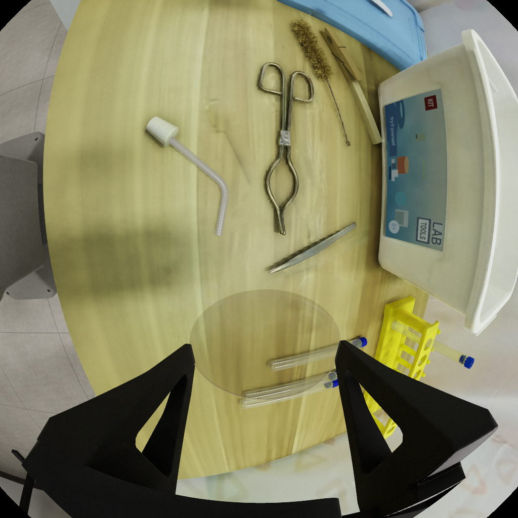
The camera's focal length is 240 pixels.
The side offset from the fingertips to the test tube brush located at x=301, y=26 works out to 49 mm to the right.
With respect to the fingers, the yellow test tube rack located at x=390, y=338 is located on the right.
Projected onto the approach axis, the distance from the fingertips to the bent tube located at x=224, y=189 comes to 147 mm.
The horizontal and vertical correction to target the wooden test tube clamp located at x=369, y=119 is 139 mm to the right and 156 mm up.
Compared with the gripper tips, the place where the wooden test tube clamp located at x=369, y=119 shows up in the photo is higher.
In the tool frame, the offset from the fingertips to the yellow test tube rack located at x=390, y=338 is 232 mm to the right, 188 mm down and 205 mm forward.
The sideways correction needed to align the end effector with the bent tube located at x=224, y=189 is 36 mm to the left.
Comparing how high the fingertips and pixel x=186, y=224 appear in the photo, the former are lower.
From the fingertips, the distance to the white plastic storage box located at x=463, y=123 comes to 267 mm.
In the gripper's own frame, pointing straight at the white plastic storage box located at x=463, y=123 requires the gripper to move up.
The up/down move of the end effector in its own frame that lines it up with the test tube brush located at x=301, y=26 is 277 mm up.
